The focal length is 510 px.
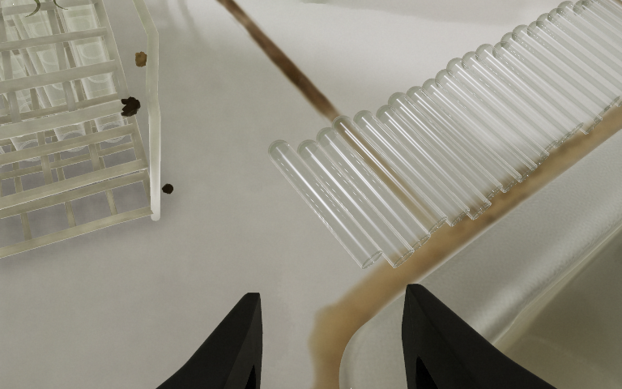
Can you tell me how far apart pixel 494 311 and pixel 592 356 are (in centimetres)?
31.2

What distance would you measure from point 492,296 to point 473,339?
0.481 ft

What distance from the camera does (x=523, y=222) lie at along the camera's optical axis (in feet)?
0.78

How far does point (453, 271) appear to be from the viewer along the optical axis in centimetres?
21.7

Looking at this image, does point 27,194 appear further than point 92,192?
No

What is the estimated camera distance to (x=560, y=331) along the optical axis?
0.45 metres

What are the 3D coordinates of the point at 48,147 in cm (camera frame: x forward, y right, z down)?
(18.1, -9.3, -1.7)

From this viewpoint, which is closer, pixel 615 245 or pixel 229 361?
pixel 229 361

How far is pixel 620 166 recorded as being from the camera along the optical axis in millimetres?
264

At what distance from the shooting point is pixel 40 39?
0.17 m

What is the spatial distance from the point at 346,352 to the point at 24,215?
137 millimetres

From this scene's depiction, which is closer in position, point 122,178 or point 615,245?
point 122,178

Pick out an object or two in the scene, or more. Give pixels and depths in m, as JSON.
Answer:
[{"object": "clear rack", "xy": [82, 114], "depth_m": 0.151}, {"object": "clear glass tube", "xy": [285, 162], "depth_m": 0.228}]

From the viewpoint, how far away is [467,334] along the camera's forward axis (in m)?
0.08

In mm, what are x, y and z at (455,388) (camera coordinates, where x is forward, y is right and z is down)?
(73, 21, 28)

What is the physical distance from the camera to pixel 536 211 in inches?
9.47

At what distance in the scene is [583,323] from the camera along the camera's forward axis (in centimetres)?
42.8

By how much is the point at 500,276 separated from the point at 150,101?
0.16 meters
